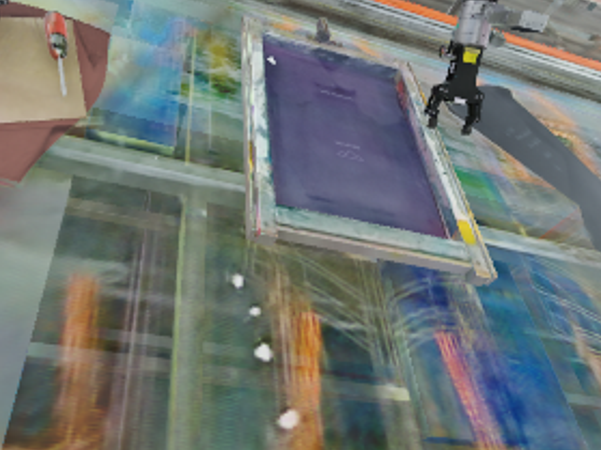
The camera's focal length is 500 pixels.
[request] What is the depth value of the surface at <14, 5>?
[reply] Seen from the camera, the surface at <14, 5> lies at a depth of 80.6 cm.
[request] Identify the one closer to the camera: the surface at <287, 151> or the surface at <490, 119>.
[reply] Measured from the camera, the closer of the surface at <287, 151> and the surface at <490, 119> is the surface at <287, 151>.
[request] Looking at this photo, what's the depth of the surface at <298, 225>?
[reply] The estimated depth of the surface at <298, 225> from the camera is 72.7 cm.
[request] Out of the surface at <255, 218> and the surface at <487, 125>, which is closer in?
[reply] Of the surface at <255, 218> and the surface at <487, 125>, the shallower in depth is the surface at <255, 218>.
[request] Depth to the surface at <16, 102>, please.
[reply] In this image, the depth of the surface at <16, 102> is roughly 67.5 cm.
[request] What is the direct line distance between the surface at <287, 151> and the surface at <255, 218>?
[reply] The estimated distance from the surface at <255, 218> to the surface at <287, 151> is 19.7 cm.
